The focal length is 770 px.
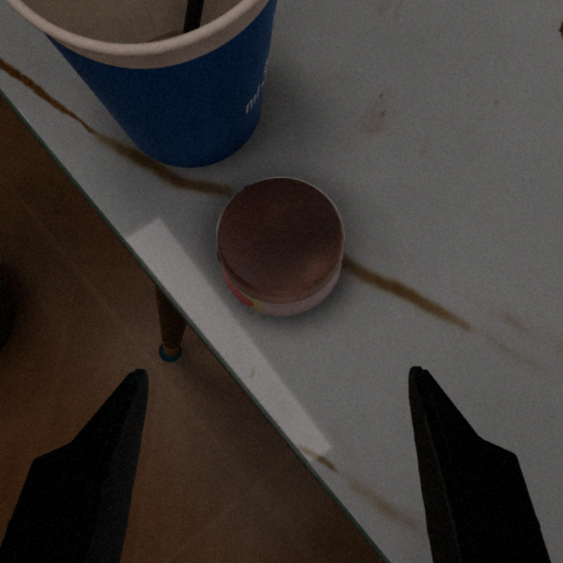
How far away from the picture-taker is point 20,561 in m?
0.120

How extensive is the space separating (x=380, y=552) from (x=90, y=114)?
0.663ft

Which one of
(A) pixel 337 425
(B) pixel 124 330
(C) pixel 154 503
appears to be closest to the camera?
(A) pixel 337 425

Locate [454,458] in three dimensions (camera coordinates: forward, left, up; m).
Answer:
(0.134, -0.031, -0.031)

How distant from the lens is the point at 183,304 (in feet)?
0.946

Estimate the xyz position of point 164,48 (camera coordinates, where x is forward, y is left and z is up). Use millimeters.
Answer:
(207, 31, 62)

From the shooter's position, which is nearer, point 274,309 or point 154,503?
point 274,309

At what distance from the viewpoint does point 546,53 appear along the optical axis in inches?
12.59

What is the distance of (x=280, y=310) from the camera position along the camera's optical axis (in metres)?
0.276

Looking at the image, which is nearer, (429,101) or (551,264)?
(551,264)

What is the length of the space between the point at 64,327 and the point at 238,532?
14.46 inches

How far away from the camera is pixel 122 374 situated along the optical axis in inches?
41.30

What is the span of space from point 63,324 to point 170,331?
25.7 centimetres

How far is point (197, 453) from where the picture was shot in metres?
1.014

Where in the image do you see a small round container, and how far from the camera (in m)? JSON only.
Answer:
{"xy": [261, 233], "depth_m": 0.267}

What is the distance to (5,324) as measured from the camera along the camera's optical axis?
1035 millimetres

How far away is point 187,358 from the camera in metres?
1.055

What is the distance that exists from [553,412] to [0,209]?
1.004 m
